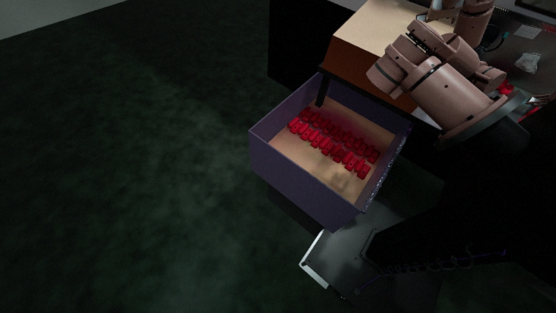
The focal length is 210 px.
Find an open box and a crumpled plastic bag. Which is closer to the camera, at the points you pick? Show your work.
Open box: at (313, 181), depth ≈ 81.0 cm
Crumpled plastic bag: at (525, 61), depth ≈ 94.8 cm
Compare the depths: 81.0 < 94.8
Answer: open box
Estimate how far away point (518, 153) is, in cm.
38.3
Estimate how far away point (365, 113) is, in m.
1.247
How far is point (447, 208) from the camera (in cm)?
49.4
